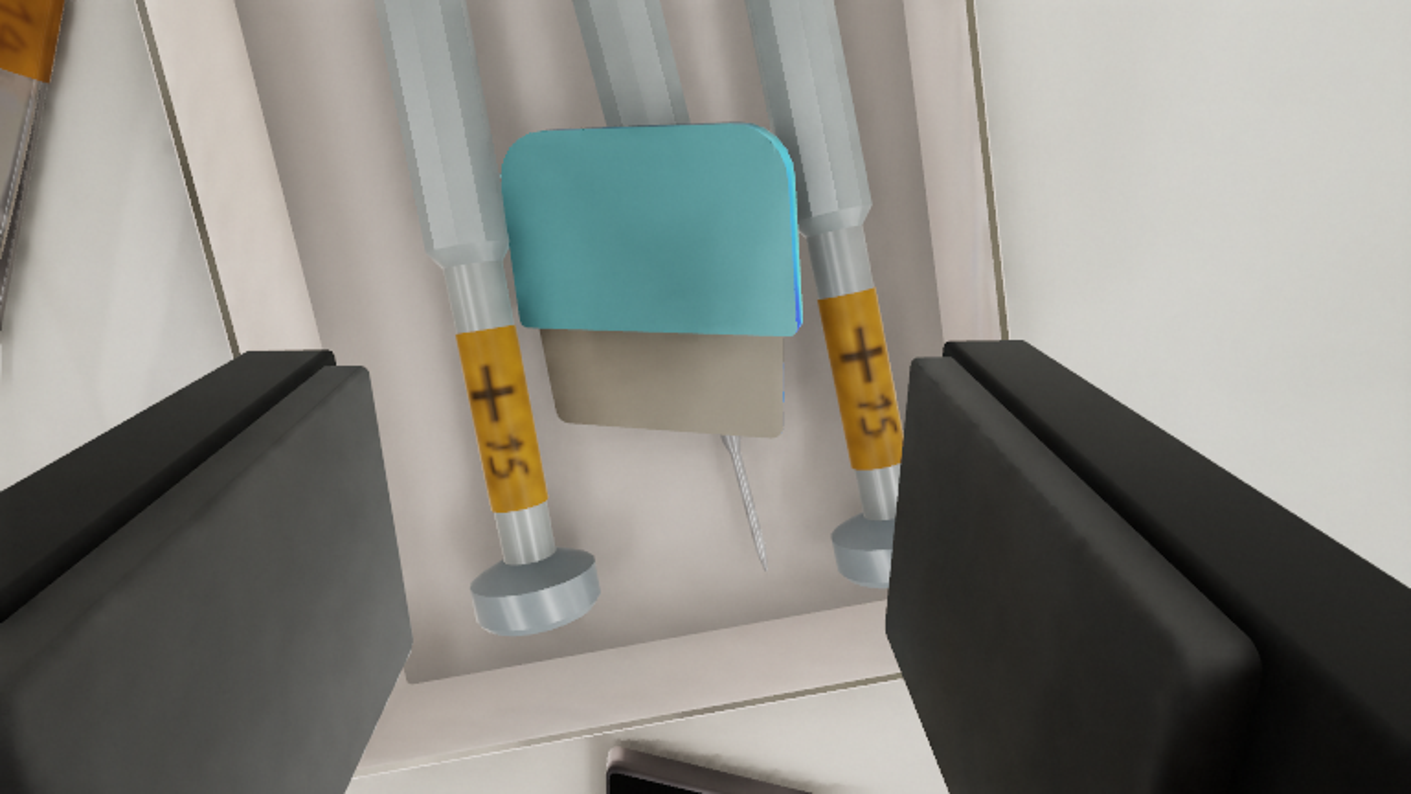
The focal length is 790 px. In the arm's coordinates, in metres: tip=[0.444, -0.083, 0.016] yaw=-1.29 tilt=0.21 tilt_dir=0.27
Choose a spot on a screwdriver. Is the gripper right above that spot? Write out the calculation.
Screwdriver: pixel (524, 578)
Spot straight below the gripper: (657, 409)
Gap right in the picture ≈ -0.018 m
Gap up in the picture ≈ -0.022 m
Picture right, in the arm's axes = (cos(yaw), sin(yaw)) = (cos(-1.29), sin(-1.29)) = (0.277, -0.961)
Picture up, in the arm's axes = (-sin(yaw), cos(yaw)) = (0.961, 0.277)
Move = gap right × picture right + gap up × picture up = -0.018 × (0.277, -0.961) + (-0.022) × (0.961, 0.277) = (-0.026, 0.011) m
Target = tip + move = (0.444, -0.083) + (-0.026, 0.011) = (0.418, -0.072) m
Distance to move = √((-0.026)² + 0.011²) = 0.028 m
Lined up (within 0.02 m)? 0.028 ≥ 0.02, so no
